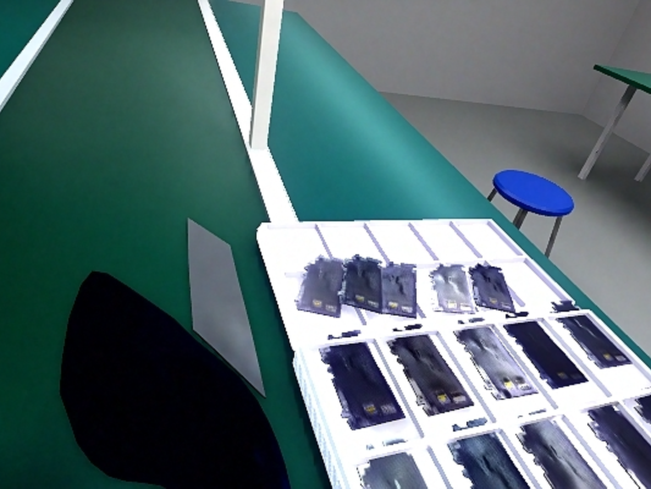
Measure the blue stool at [542, 198] to the black sheet at [220, 438], straight line. Report lengths in centimetres.
Answer:
160.6 centimetres
Compute the depth of the surface at [236, 105] in camera coordinates. Report lengths in centimetres.
Answer:
103.9 centimetres
Give me the depth of the blue stool at [542, 198]. Report lengths in centimetres.
Answer:
167.8 centimetres
Using depth, how far is the surface at [528, 460] from the grey sheet at [230, 325], in centimetres?
Answer:
32.7 centimetres
How distant is the surface at [308, 269] from the surface at [502, 302], in centimetres?
Answer:
25.9 centimetres
